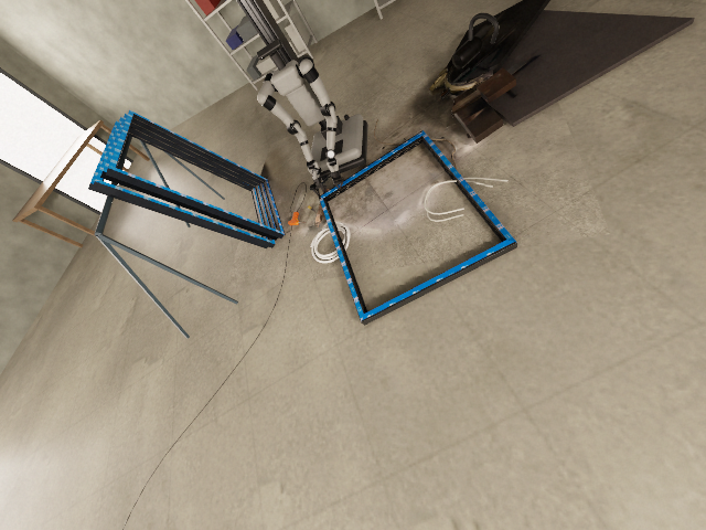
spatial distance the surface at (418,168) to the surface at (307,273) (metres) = 1.08
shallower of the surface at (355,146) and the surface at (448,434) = surface at (448,434)
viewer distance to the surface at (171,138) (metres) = 2.38
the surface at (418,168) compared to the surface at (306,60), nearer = surface at (306,60)
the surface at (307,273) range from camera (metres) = 2.09
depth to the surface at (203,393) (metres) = 2.03
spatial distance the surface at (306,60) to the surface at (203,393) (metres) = 2.27
